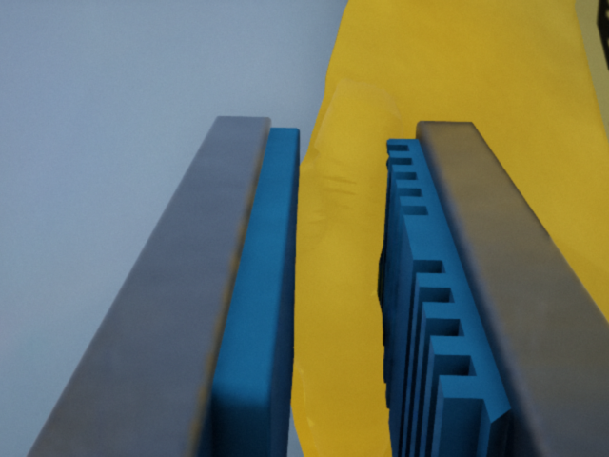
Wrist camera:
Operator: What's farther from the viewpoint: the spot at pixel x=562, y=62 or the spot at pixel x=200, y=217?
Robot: the spot at pixel x=562, y=62
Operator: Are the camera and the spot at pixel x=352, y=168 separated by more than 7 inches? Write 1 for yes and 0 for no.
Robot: 0
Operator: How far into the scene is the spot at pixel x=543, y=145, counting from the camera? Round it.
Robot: about 4 inches
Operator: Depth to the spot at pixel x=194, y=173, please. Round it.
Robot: about 3 inches
